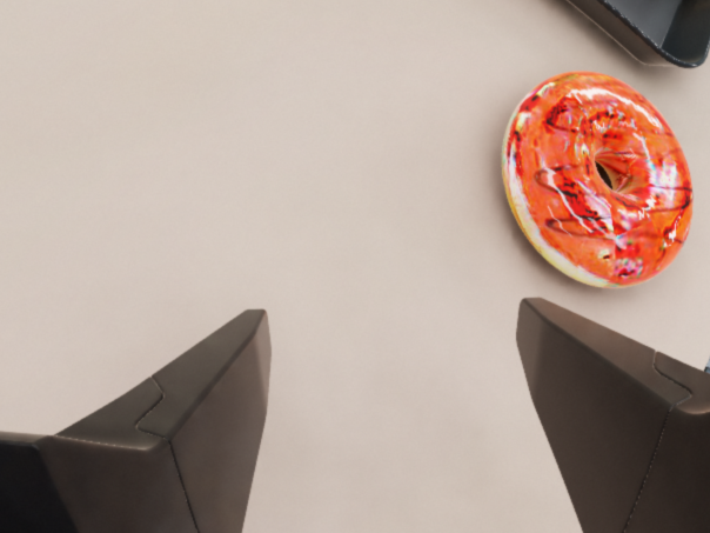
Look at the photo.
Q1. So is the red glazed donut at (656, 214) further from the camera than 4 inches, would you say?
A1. yes

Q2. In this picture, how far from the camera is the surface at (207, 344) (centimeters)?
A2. 8.9 centimeters

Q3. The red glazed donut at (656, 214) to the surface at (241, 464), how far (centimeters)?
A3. 18.4 centimeters

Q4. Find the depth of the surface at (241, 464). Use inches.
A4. 3.4 inches

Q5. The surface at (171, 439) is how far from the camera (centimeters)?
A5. 6.0 centimeters

